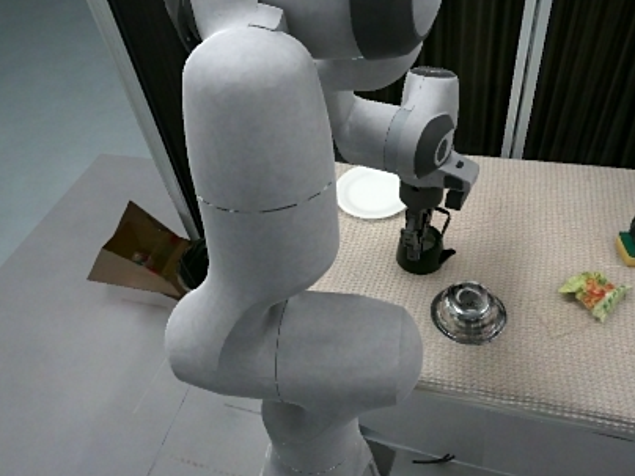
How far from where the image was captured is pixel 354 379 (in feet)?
1.534

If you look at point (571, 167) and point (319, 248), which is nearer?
point (319, 248)

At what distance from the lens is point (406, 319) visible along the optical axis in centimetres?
49.0

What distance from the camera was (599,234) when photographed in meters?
1.032

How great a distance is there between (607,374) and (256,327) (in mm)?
642

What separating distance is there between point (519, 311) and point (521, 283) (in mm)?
65

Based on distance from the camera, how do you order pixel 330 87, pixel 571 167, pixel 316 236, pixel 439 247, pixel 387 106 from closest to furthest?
pixel 316 236 < pixel 330 87 < pixel 387 106 < pixel 439 247 < pixel 571 167

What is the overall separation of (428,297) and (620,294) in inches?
12.87

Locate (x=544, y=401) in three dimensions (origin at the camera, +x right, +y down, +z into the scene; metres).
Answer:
(0.351, 0.252, 0.816)

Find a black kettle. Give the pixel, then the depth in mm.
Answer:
(429, 253), 975 mm

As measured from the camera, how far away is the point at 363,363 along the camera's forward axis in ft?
1.526

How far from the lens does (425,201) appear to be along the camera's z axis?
875 mm

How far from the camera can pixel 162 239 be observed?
6.725 feet

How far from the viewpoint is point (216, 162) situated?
36.0cm

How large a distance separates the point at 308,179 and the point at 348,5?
117mm

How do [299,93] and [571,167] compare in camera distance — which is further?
[571,167]

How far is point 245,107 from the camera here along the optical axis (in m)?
0.337

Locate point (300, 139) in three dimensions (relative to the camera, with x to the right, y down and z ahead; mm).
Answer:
(-11, -66, 358)
